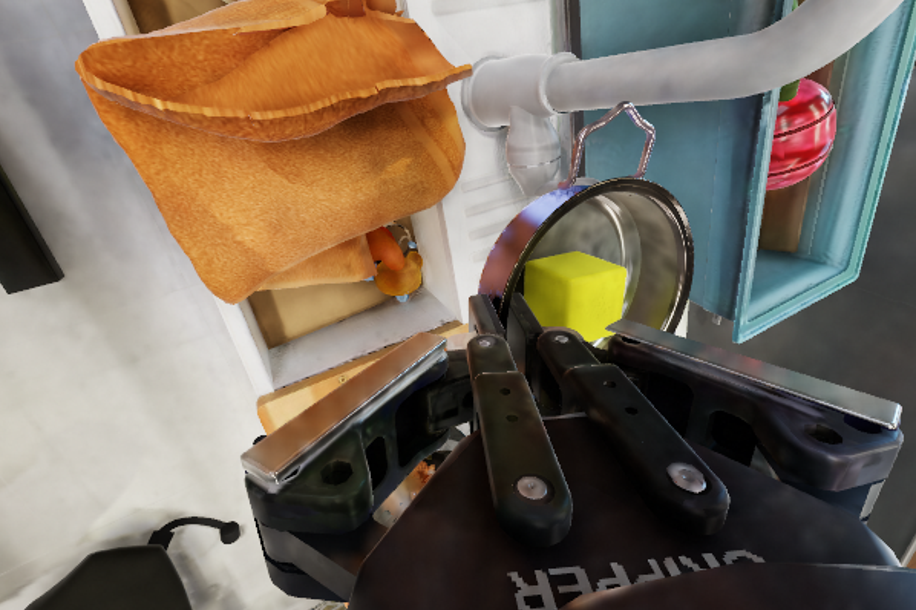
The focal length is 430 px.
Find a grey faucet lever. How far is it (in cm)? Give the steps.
Location: (532, 149)
Edges: (533, 114), (533, 196)
Apparent size = 196 - 114 = 82 px
True size: about 4.8 cm
Depth = focal length * true size / apparent size = 430 * 4.8 / 82 = 25.2 cm
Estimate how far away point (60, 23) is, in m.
0.607
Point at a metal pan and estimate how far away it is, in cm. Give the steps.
Location: (601, 216)
Edges: (513, 218), (687, 217)
Apparent size = sqrt((687 - 513)^2 + (218 - 217)^2) = 174 px
True size: about 7.2 cm
Depth = focal length * true size / apparent size = 430 * 7.2 / 174 = 17.8 cm
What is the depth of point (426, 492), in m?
0.078
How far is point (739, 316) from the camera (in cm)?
20.5
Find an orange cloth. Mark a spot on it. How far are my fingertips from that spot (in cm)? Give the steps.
Where the fingertips would meet: at (495, 314), depth: about 17.0 cm
Orange cloth: at (253, 94), depth: about 20.0 cm
Ahead = object depth - fingertip depth = 20.0 - 17.0 = 3.0 cm
Right of the fingertips: about -10.7 cm
Down from the fingertips: about -10.0 cm
Distance = sqrt(ahead^2 + right^2 + down^2) = sqrt(3.0^2 + (-10.7)^2 + (-10.0)^2) = 14.9 cm
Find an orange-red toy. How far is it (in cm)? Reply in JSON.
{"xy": [377, 239], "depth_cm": 34.7}
